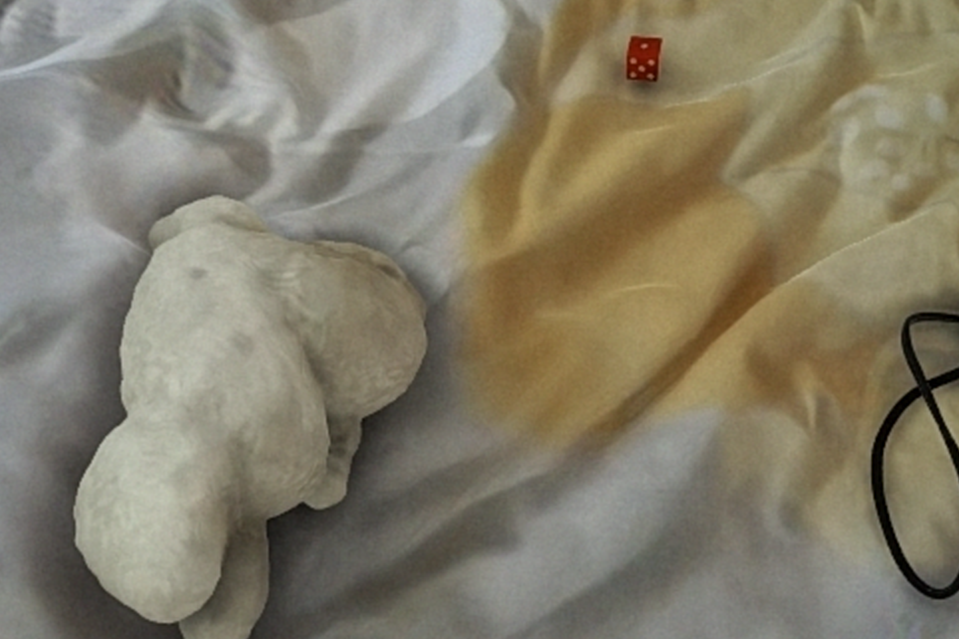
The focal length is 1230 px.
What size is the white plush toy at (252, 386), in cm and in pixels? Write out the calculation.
True size ≈ 14.2 cm
Endpoints: (169, 623), (304, 242)
Apparent size = √((304 − 169)² + (623 − 242)²) = 404 px
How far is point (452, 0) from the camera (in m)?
0.62
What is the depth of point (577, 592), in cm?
42.8
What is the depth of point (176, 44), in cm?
55.4
